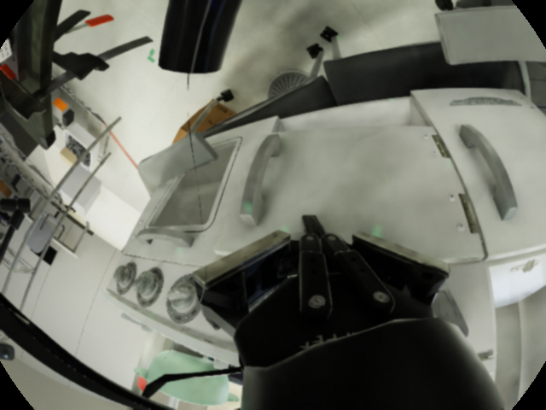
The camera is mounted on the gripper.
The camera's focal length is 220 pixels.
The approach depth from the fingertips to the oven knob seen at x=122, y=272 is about 2.3 in.
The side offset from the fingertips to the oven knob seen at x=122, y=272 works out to 10.2 in left.
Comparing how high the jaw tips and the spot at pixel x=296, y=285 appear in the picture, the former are higher.
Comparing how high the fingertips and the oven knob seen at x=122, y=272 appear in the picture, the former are higher.
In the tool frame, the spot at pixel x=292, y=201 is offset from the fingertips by 0.4 in left, 0.3 in up and 1.5 in forward.
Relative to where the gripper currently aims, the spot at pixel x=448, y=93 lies 10.0 in right and 6.4 in up.
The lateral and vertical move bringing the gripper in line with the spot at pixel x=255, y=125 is 2.4 in left and 3.3 in up.
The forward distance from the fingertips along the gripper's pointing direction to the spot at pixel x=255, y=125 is 10.5 in.
